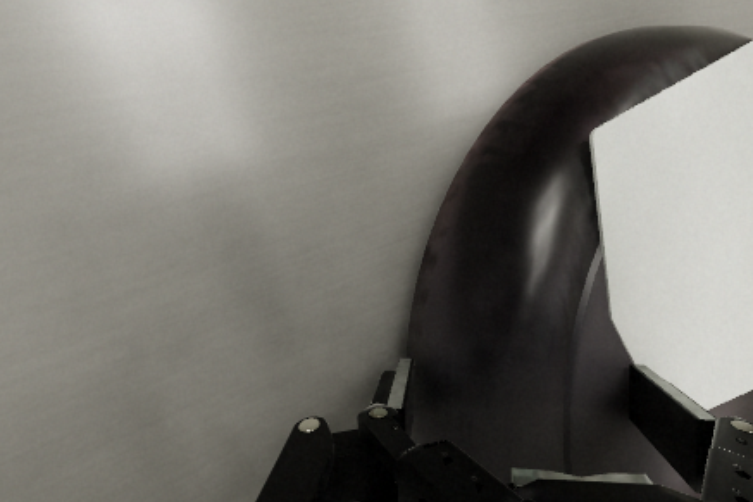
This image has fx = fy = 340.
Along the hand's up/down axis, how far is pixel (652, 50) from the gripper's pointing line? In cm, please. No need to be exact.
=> 14 up
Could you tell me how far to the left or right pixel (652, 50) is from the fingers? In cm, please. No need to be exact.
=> 6 to the right
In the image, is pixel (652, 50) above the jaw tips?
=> yes
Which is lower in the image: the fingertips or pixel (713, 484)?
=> pixel (713, 484)
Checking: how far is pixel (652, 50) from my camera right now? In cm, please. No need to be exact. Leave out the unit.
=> 15
